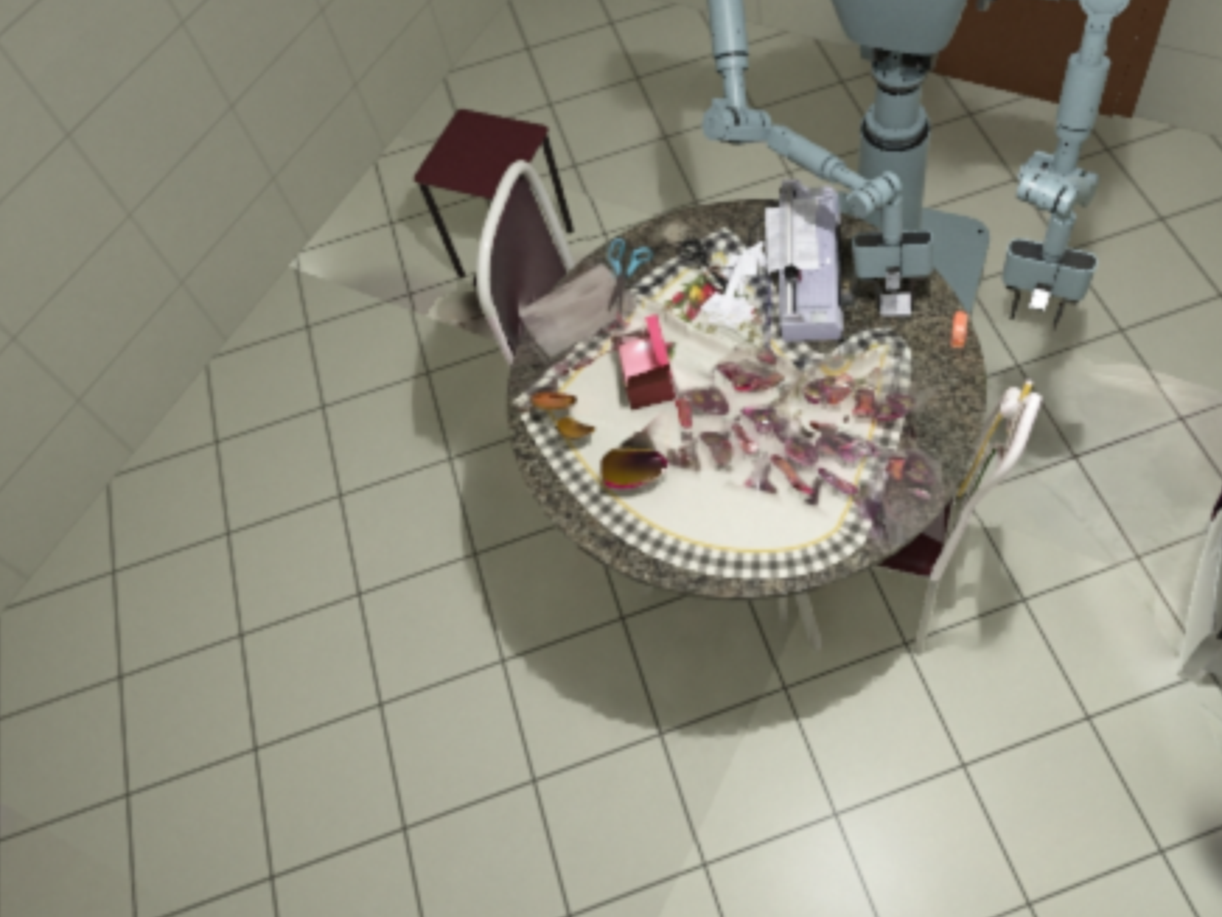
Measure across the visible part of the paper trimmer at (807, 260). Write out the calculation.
Real size: about 13.1 cm
Edges: (779, 260), (840, 260)
Size in the image = 840 - 779 = 61 px
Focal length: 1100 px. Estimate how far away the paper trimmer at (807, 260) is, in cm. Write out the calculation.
Distance = focal length * real size / size in the image = 1100 * 13.1 / 61 = 236.2 cm
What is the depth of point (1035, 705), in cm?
268.0
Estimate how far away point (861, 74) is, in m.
3.865
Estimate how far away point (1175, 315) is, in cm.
322.8
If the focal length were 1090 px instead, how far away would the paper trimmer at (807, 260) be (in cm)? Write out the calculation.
Distance = focal length * real size / size in the image = 1090 * 13.1 / 61 = 234.1 cm
